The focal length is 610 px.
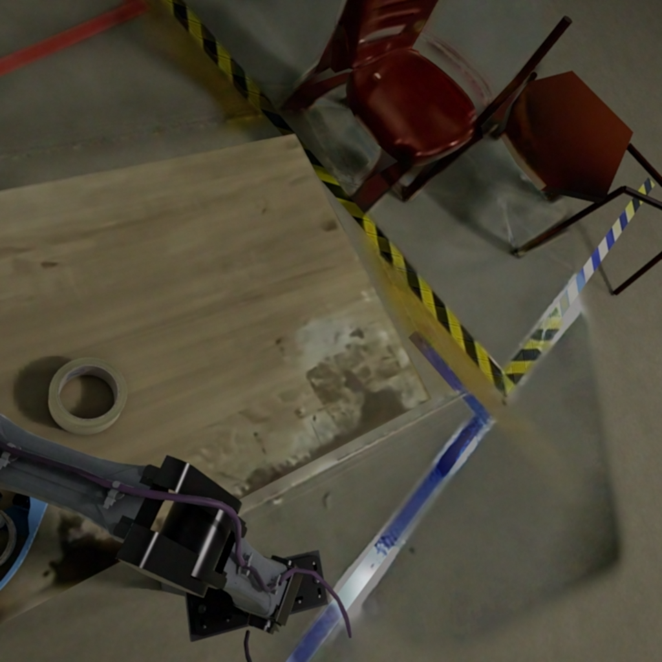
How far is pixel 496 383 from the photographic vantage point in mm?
2180

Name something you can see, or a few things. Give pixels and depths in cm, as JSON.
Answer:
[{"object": "red plastic chair", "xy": [386, 33], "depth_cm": 180.9}, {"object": "off-white tape roll", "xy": [106, 419], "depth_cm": 85.1}]

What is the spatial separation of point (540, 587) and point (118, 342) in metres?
1.656

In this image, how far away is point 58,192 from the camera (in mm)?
981

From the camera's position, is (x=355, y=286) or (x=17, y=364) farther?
(x=355, y=286)

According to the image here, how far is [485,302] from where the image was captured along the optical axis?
228.6 cm

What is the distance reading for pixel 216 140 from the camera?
2031 millimetres

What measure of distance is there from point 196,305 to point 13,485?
52.7cm

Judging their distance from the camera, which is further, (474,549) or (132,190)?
(474,549)

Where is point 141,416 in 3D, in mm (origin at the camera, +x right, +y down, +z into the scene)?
(-285, 128, 920)

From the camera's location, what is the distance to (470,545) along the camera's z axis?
75.69 inches

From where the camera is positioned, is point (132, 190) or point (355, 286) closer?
point (132, 190)

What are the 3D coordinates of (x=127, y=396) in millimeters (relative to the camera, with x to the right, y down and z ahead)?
(-307, 99, 921)

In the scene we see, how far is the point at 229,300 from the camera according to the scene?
104.2 cm

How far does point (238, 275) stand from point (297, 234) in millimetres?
151

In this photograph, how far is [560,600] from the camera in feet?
6.537

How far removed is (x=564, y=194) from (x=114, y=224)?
5.029 feet

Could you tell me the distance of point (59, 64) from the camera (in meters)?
1.886
